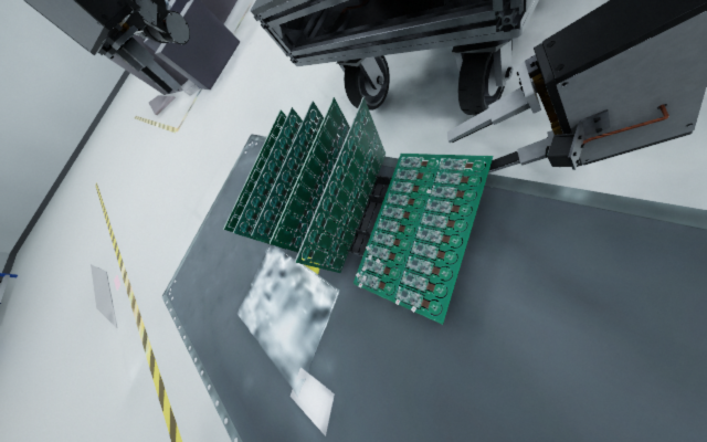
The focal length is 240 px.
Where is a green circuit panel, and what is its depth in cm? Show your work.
Pixel: (359, 153)
Edge pixels: (317, 267), (375, 127)
Size in pixels = √((375 − 317)² + (267 − 127)²) = 152 px
Real size ≈ 21.8 cm
Distance from the camera = focal length × real size / size in pixels = 240 × 21.8 / 152 = 34.4 cm
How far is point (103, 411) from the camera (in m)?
1.01
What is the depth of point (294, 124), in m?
0.41
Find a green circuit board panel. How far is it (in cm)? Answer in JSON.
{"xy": [378, 252], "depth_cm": 35.4}
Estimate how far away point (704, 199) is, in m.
0.34
